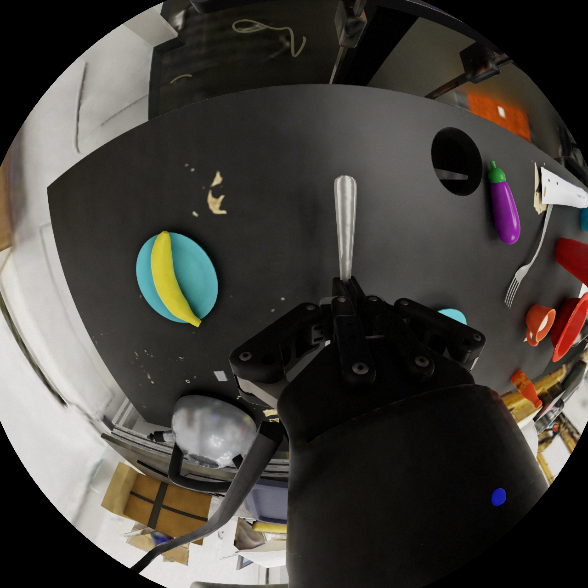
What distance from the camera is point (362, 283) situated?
207 mm

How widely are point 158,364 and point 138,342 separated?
0.044m

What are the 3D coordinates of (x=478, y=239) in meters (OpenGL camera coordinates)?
(0.205, 0.061, -0.180)

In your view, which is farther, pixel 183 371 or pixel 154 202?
pixel 183 371

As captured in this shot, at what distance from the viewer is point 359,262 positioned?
7.80 inches

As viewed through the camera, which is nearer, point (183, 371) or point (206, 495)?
point (183, 371)

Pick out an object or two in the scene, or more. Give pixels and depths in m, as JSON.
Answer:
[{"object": "yellow toy banana", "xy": [163, 256], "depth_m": 0.175}, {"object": "small orange cup", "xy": [540, 313], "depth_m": 0.188}, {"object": "purple toy eggplant", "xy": [507, 224], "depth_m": 0.144}, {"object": "kettle", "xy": [206, 416], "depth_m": 0.245}]

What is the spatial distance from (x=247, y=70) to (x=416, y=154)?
0.984 metres

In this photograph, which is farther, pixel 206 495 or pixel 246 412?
pixel 206 495

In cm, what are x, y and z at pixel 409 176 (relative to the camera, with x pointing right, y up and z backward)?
(10.4, 10.6, -16.0)

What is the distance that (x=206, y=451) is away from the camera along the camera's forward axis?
0.735 feet

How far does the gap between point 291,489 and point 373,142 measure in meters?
0.221

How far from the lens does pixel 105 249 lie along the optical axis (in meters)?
0.192

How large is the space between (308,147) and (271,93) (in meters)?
0.062

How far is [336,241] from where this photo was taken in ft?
0.624

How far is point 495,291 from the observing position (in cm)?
20.6

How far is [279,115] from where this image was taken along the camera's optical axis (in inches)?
5.58

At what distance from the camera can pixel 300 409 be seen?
0.065m
